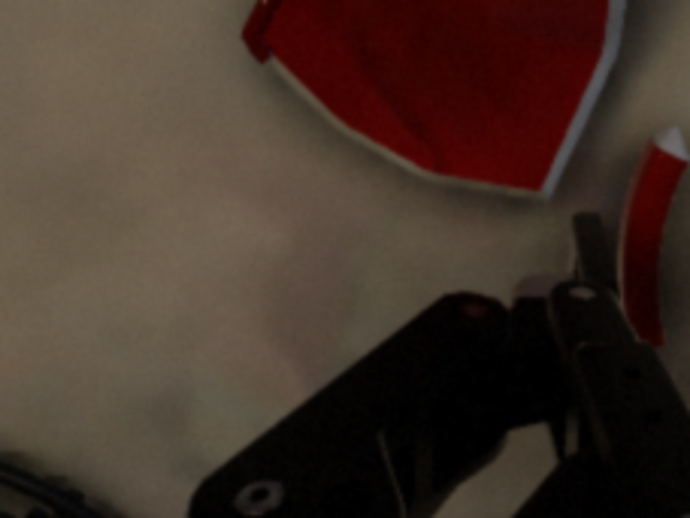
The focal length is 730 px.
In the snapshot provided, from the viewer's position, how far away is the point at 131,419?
0.23 meters

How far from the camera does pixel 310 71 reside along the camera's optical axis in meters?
0.16

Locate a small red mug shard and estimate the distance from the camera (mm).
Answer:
(643,289), 161 mm

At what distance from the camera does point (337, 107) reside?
0.17 metres

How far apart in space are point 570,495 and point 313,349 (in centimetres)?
12.6

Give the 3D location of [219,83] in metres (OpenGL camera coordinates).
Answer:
(-0.027, 0.042, -0.179)

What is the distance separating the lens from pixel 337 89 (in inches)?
6.47

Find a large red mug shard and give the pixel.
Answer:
(503,34)

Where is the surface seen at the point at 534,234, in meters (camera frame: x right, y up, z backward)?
(0.048, 0.006, -0.177)

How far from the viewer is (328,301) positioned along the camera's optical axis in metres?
0.20

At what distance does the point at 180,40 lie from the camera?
0.18 m

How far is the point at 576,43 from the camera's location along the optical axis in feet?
0.48

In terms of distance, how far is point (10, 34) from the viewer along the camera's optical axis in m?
0.19
